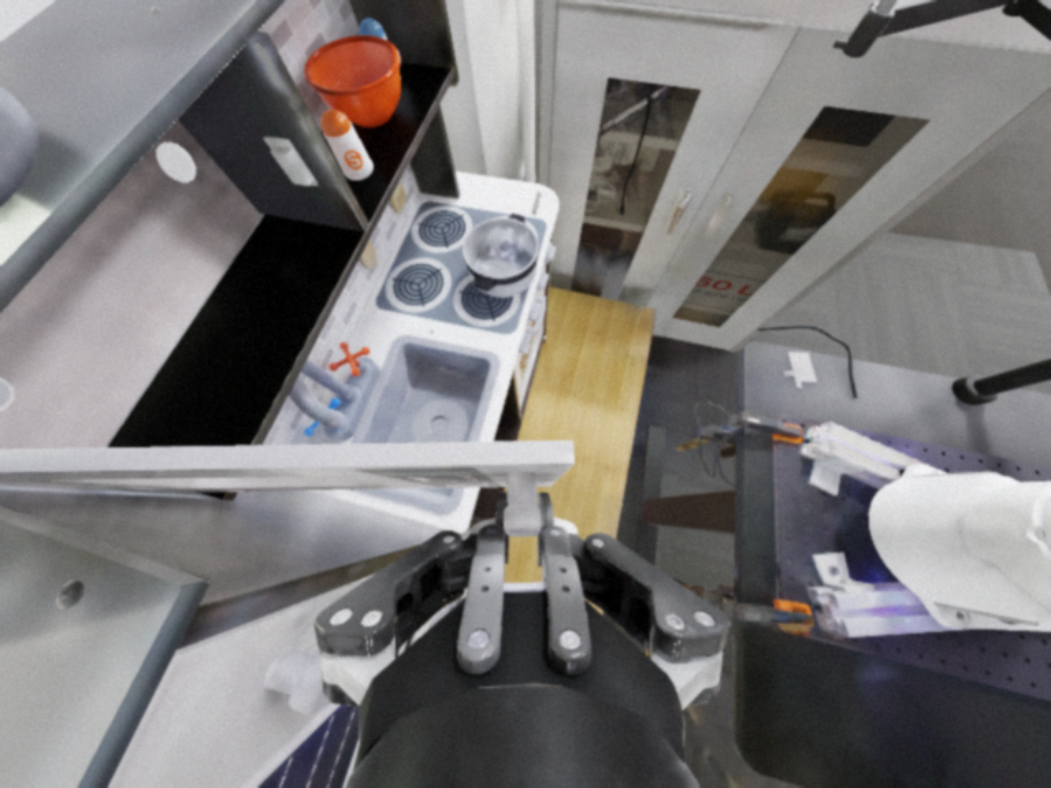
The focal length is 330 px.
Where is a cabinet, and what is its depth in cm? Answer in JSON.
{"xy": [616, 186], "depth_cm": 90.1}
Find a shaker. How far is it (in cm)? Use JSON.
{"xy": [344, 148], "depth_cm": 34.6}
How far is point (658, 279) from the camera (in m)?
1.171
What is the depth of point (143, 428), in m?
0.284
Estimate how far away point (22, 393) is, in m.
0.231
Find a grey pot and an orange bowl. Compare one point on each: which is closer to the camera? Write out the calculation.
Grey pot: pixel (498, 270), depth ≈ 58.2 cm
Orange bowl: pixel (367, 77), depth ≈ 41.3 cm
Compare the depths: 41.3 < 58.2
Answer: orange bowl
